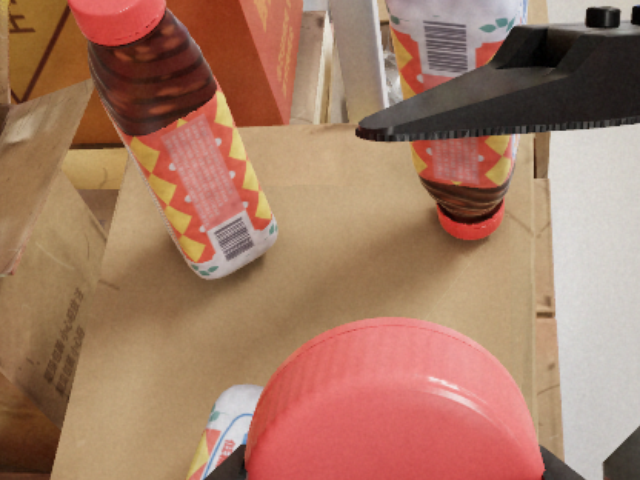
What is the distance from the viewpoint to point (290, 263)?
0.58m

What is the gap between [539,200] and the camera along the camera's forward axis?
3.394 ft

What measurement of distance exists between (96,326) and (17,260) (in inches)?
3.02

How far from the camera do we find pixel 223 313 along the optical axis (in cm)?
56.5

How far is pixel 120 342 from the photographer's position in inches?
22.28

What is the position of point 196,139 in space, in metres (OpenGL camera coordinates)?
(-0.061, 0.050, -0.473)

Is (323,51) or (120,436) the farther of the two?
(323,51)

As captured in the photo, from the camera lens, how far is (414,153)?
0.49 metres

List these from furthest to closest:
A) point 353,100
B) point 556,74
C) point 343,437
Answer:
point 353,100, point 556,74, point 343,437

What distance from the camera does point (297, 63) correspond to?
3.908 feet

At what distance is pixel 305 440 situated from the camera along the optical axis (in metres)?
0.11

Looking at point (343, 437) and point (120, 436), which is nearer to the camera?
point (343, 437)

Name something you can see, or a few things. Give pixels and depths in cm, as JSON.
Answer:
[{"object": "red capped tea bottle", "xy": [199, 173], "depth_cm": 49.2}]

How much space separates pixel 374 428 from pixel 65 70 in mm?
1015

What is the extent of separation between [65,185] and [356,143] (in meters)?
0.32

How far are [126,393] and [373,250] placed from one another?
16.6cm

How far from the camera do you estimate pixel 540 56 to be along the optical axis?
0.15 metres

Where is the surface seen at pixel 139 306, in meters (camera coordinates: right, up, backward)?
(-0.109, -0.040, -0.577)
